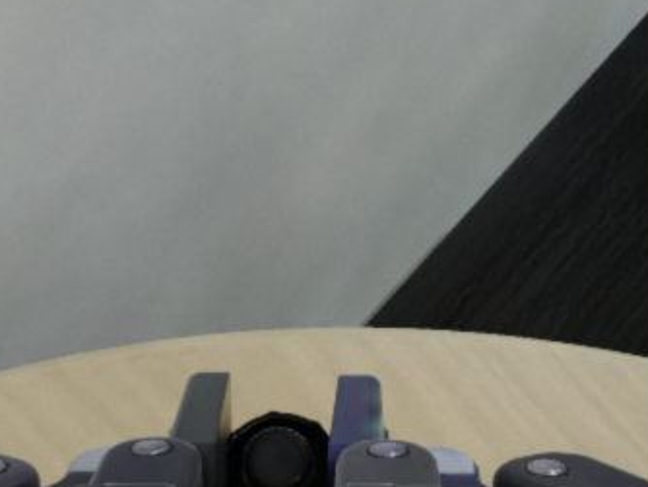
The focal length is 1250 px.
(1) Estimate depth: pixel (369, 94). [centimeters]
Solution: About 75.7 cm.
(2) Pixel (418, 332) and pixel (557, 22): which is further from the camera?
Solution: Pixel (557, 22).
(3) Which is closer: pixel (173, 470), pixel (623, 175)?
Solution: Pixel (173, 470).
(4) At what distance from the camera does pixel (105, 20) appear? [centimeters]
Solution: About 47.5 cm.
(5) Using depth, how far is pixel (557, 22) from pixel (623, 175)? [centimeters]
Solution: About 23.5 cm.
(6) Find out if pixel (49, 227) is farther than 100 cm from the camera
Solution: No.
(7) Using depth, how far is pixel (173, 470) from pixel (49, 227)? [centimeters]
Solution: About 41.0 cm.
